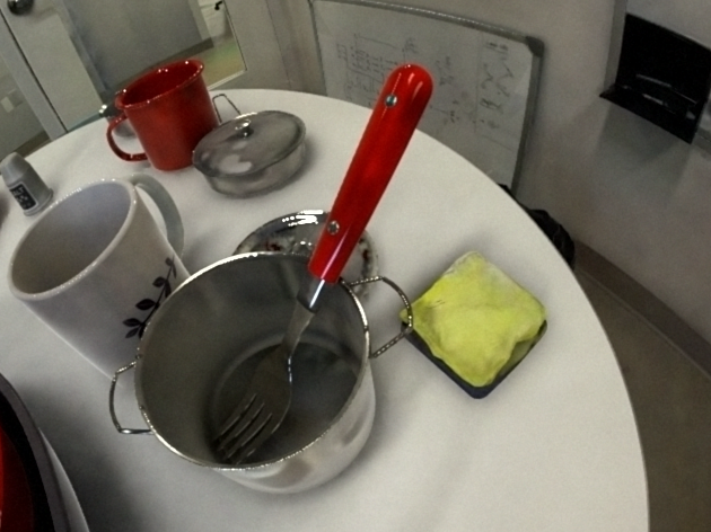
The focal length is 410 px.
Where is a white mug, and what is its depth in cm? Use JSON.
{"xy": [93, 299], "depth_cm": 16.1}
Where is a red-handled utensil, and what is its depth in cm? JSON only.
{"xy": [347, 212], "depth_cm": 14.3}
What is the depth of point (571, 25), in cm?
60.8
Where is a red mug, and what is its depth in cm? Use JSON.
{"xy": [176, 106], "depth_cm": 32.1}
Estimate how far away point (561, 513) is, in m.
0.132
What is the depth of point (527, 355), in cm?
18.5
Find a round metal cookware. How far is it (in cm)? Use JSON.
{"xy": [217, 157], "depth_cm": 30.7}
